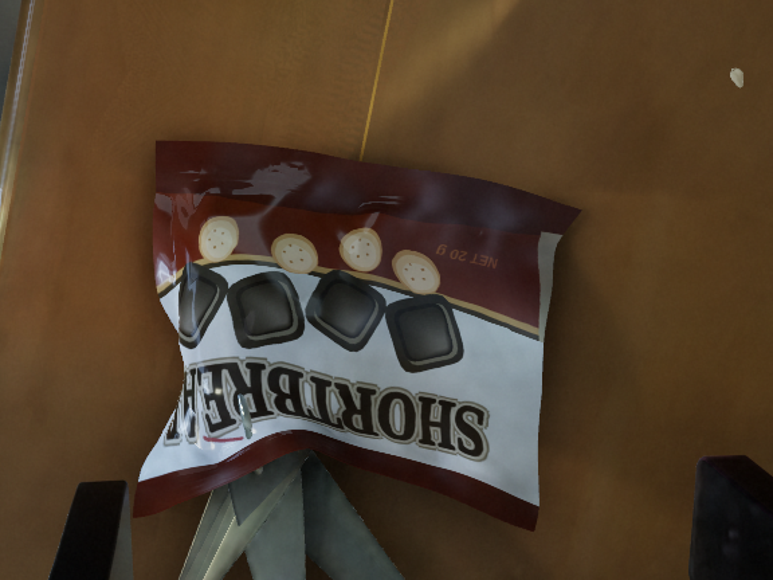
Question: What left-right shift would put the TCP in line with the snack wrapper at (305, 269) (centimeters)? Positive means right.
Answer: -1.0

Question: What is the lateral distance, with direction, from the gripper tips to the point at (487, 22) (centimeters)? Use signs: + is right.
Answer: +3.7

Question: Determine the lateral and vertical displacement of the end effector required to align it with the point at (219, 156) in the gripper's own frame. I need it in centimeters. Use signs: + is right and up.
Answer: [-2.8, +4.5]

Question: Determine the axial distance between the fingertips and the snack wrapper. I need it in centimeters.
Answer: 6.8

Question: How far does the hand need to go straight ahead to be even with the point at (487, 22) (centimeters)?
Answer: 9.9

